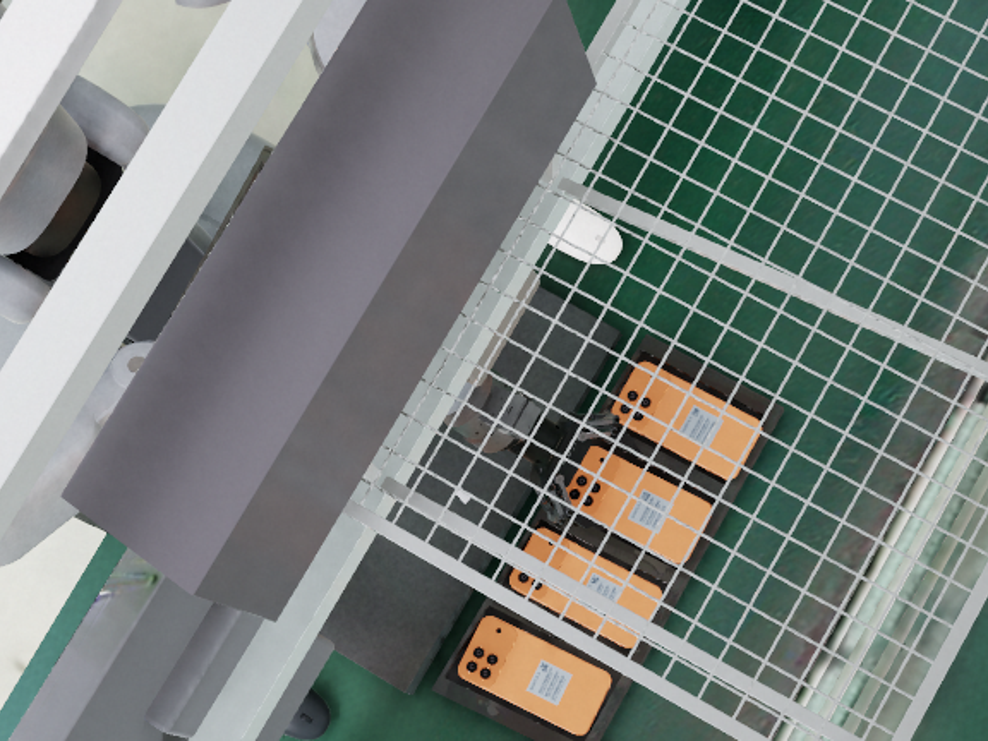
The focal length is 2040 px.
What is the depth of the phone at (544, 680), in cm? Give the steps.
True size ≈ 16.2 cm
Edge pixels: (470, 643), (599, 708)
Size in the image = √((599 - 470)² + (708 - 643)²) = 144 px
Depth = focal length · true size / size in the image = 2040 · 16.2 / 144 = 229.5 cm
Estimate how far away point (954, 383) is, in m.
2.303
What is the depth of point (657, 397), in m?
2.311
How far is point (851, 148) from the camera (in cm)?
237.6
